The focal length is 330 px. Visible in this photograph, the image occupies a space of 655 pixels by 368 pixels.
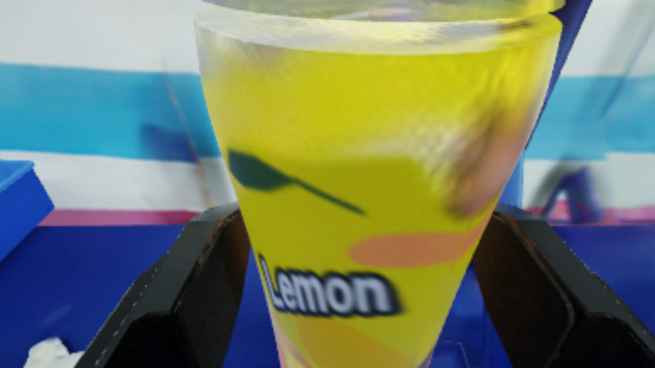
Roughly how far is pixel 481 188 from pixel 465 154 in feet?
0.033

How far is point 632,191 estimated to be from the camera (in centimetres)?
34.8

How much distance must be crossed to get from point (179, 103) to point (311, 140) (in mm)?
280

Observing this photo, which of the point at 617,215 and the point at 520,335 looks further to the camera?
the point at 617,215

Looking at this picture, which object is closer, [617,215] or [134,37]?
[134,37]

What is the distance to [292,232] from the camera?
2.28 inches

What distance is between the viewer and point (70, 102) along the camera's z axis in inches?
11.38

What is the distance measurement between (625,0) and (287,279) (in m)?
0.322

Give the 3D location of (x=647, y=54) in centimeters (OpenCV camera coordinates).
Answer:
(26.1, -10.5, 26.0)

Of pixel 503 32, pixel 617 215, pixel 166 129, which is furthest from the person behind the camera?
pixel 617 215

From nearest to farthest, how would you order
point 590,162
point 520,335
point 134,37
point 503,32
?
point 503,32
point 520,335
point 134,37
point 590,162

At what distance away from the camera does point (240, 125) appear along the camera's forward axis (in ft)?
0.163

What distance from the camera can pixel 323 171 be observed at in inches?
1.83

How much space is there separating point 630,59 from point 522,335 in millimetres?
316

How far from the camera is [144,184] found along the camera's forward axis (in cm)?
33.7

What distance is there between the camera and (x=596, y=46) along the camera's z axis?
256 millimetres

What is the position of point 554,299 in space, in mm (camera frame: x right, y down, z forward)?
(40, 20, 55)

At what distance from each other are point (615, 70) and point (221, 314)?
1.151 ft

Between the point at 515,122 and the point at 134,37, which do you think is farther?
the point at 134,37

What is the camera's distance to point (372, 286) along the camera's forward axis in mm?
62

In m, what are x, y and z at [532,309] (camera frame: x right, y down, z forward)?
(0.041, 0.025, 0.062)

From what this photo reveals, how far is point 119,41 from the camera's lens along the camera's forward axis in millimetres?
262
